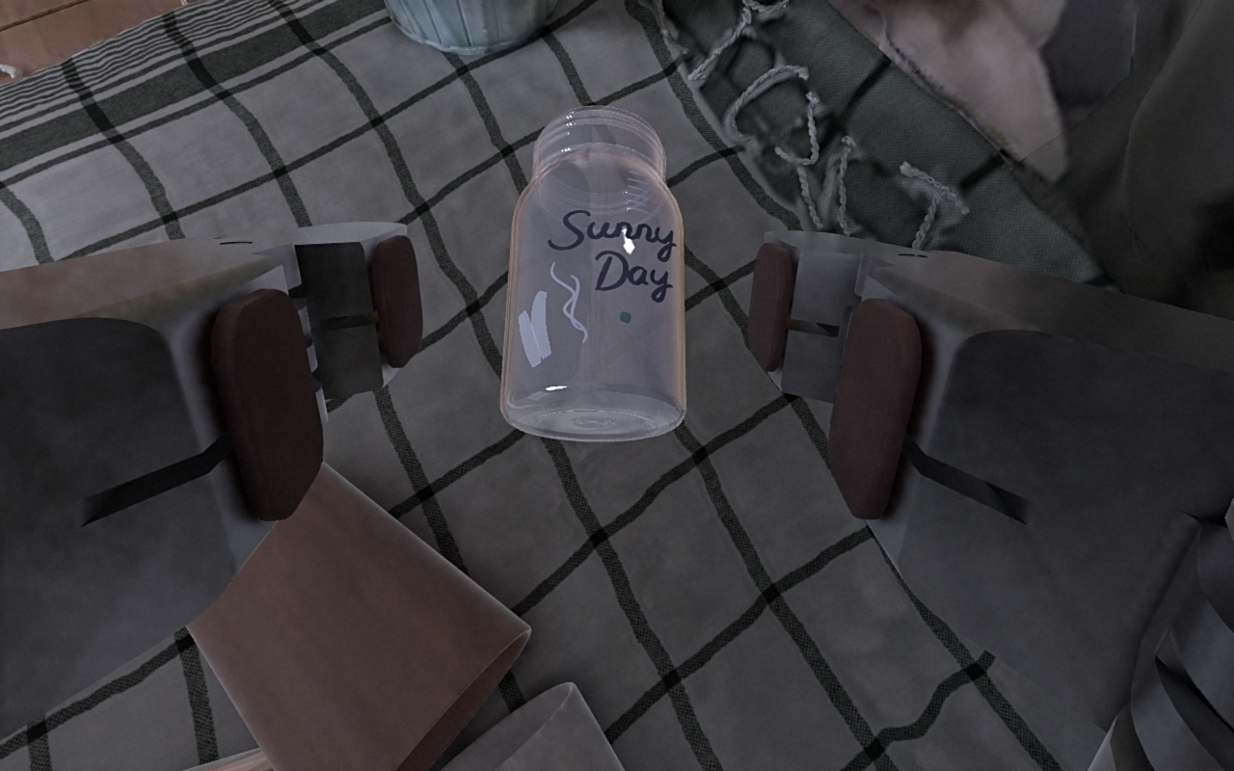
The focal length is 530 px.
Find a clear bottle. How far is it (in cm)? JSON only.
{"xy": [627, 355], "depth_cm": 17.3}
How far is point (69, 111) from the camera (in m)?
0.28
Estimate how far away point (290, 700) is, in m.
0.14
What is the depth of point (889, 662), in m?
0.21
